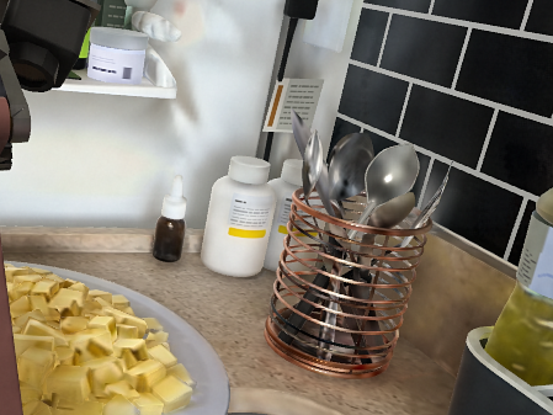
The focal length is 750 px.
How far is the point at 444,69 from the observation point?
28.47 inches

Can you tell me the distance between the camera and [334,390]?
58.8 centimetres

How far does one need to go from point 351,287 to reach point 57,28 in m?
0.447

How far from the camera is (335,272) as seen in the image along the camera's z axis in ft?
2.031

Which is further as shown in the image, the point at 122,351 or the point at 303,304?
the point at 303,304

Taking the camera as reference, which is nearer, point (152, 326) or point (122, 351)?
point (122, 351)

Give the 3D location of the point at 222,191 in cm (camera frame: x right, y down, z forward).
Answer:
(-5.4, -1.6, 74.6)

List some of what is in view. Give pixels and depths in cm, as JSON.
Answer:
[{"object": "spoon", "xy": [315, 163], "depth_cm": 63.3}, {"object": "copper wire cutlery holder", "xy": [344, 362], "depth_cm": 61.8}, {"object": "white jar", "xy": [121, 73], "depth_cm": 70.4}]

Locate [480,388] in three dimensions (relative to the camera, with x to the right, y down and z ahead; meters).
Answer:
(0.128, 0.116, 0.505)

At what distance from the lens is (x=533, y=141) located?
24.95 inches

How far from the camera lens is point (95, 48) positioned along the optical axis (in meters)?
0.702

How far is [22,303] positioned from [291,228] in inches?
9.07

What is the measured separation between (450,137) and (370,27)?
0.173 m

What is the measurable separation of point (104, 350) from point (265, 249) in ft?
0.996

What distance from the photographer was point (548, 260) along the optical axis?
0.493 m

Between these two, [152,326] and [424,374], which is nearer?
[152,326]

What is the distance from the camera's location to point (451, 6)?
0.719 meters

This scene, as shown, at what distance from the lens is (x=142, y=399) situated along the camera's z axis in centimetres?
48.0
